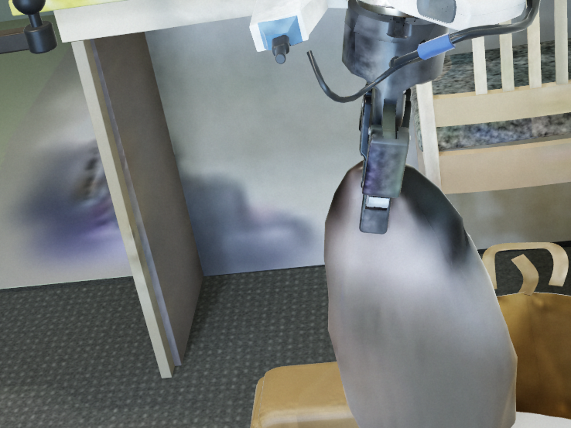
(1) Say the depth of the spot at (132, 215). Say it as you would aloud.
Solution: two hundred thirty-six centimetres
(2) closer to camera: the spot at (181, 9) or the spot at (548, 311)?
Solution: the spot at (548, 311)
(3) Could you estimate how far the spot at (102, 354) is from the camera? Say it as you would aloud.
Solution: two hundred sixty-eight centimetres
(4) I'd like the distance from the camera to the spot at (569, 266). Say it as you would aloud.
Solution: two hundred sixty-seven centimetres
(5) I'd like the distance from the camera to the spot at (176, 189). Say it as you would aloud.
Solution: two hundred seventy-one centimetres
